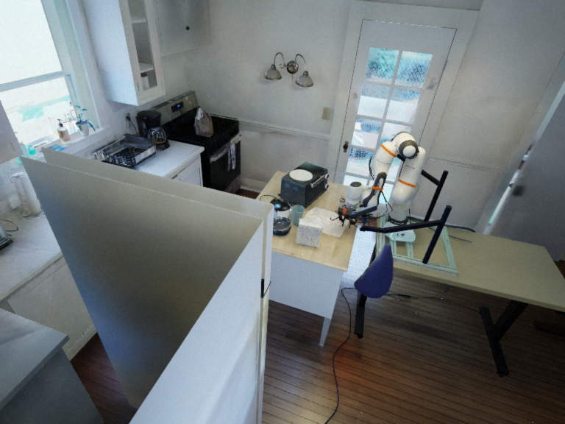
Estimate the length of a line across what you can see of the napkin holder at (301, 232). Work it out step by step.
True span ≈ 15.6 cm
Edge pixels: (296, 235), (320, 240)
Apparent span = √((320 - 296)² + (240 - 235)²) = 25 px
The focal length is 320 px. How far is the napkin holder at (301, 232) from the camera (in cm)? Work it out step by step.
Depth = focal length · true span / apparent span = 320 · 15.6 / 25 = 199.7 cm
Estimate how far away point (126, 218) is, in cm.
105.5
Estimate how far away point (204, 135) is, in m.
3.311
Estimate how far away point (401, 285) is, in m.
3.089
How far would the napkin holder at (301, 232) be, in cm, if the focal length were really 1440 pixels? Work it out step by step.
Depth = focal length · true span / apparent span = 1440 · 15.6 / 25 = 898.6 cm
